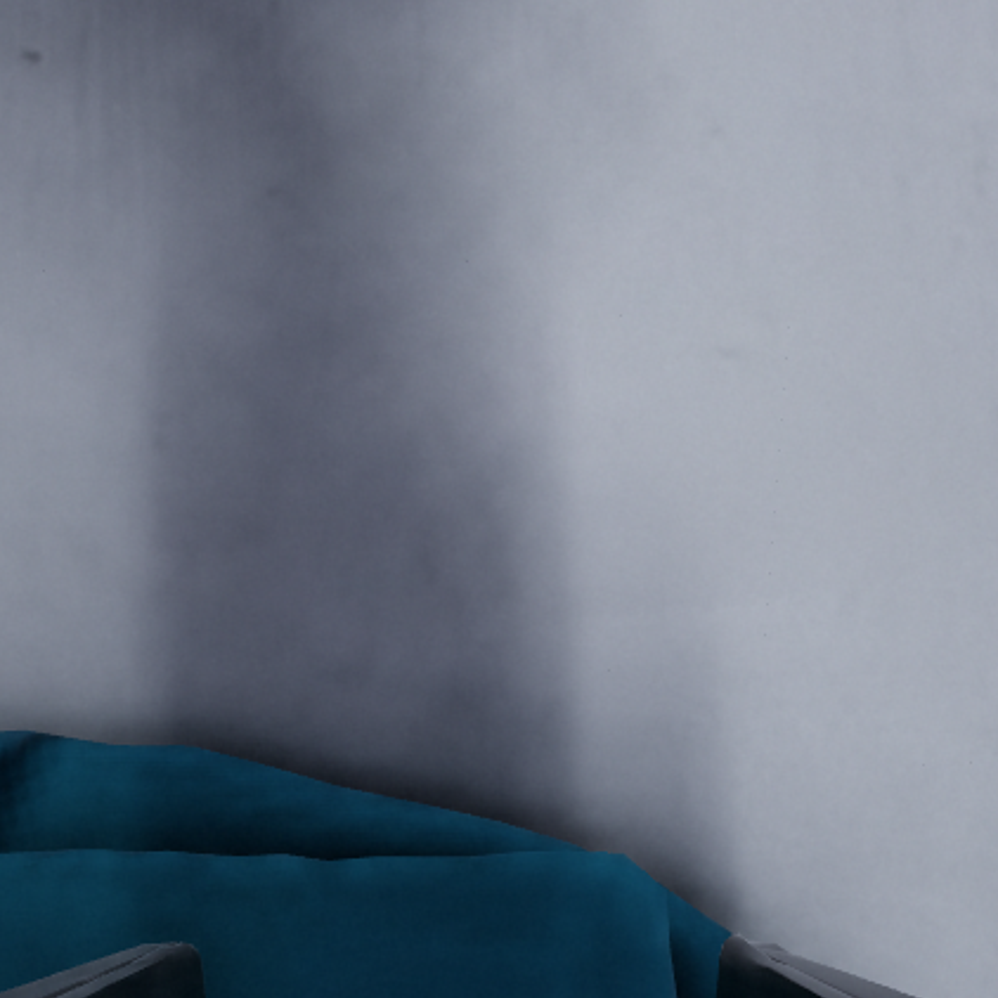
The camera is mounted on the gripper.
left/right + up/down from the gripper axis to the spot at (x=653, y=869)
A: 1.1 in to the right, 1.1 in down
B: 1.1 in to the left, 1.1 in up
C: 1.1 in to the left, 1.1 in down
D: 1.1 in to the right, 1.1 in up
A
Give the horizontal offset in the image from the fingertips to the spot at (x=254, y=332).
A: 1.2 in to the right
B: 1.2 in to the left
B
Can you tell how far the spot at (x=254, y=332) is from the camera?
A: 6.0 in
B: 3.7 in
A
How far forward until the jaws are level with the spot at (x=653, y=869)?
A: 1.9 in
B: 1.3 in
B
